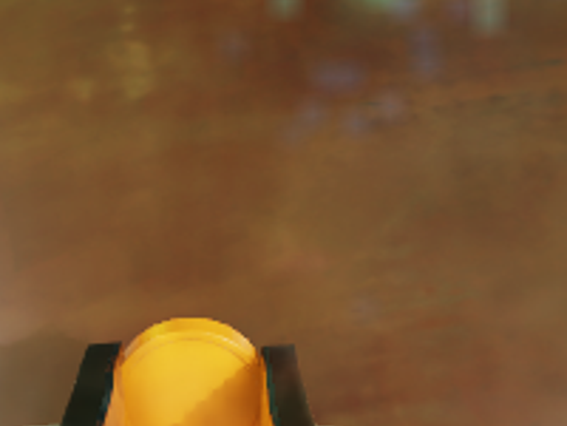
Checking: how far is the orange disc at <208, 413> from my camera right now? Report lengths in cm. 15
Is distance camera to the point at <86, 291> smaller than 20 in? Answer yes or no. Yes
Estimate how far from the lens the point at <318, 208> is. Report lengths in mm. 245
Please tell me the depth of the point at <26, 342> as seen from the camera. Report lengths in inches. 9
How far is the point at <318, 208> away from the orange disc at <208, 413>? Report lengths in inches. 4
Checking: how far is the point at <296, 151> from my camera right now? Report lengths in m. 0.25
